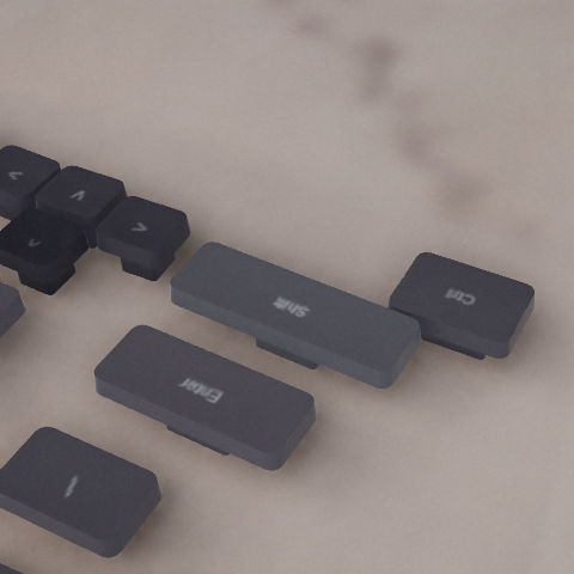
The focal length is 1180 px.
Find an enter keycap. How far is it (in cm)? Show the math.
Pixel: (193, 388)
Opposite edges: (105, 356), (302, 439)
Apparent size = √((302 - 105)² + (439 - 356)²) = 214 px
Actual size ≈ 4.0 cm
Depth = focal length · actual size / apparent size = 1180 · 4.0 / 214 = 22.1 cm
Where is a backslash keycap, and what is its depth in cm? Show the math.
Pixel: (118, 504)
Opposite edges: (10, 458), (143, 522)
Apparent size = √((143 - 10)² + (522 - 458)²) = 148 px
Actual size ≈ 2.6 cm
Depth = focal length · actual size / apparent size = 1180 · 2.6 / 148 = 20.7 cm
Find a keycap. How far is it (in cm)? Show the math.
Pixel: (124, 236)
Opposite edges: (115, 206), (174, 260)
Apparent size = √((174 - 115)² + (260 - 206)²) = 80 px
Actual size ≈ 1.7 cm
Depth = focal length · actual size / apparent size = 1180 · 1.7 / 80 = 25.1 cm
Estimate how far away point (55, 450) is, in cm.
20.1
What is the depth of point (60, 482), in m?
0.196
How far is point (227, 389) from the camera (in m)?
0.211
